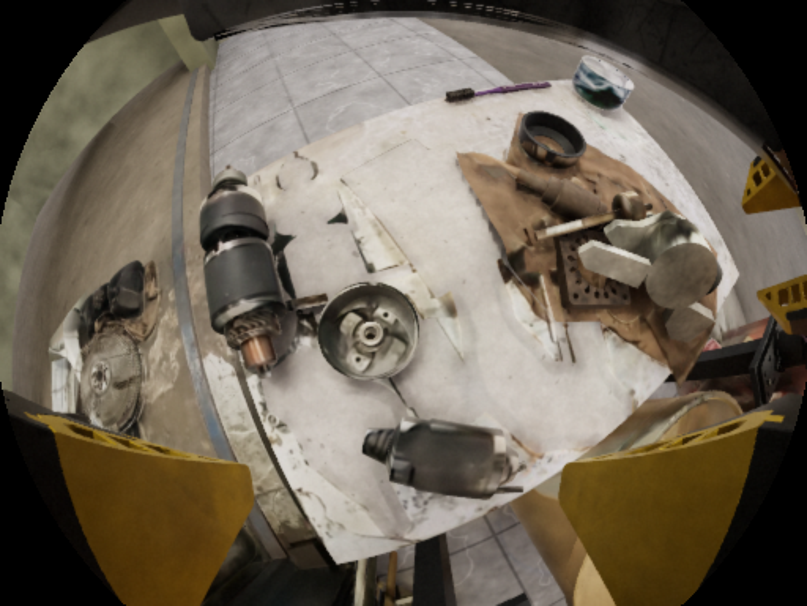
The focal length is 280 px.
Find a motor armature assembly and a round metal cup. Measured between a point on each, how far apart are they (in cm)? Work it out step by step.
Motor armature assembly: at (232, 295), depth ≈ 16.5 cm
Round metal cup: at (382, 325), depth ≈ 21.4 cm
Gap in the image plane ≈ 10.0 cm
Depth gap = 21.4 − 16.5 = 4.9 cm
Distance = √(gap in the image plane² + depth gap²) = √(10.0² + 4.9²) = 11.1 cm
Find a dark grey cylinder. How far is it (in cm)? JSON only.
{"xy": [446, 456], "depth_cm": 14.5}
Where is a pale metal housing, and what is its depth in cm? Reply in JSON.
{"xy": [664, 265], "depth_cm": 15.0}
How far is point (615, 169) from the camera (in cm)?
24.8
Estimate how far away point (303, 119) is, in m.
0.943
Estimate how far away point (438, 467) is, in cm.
14.3
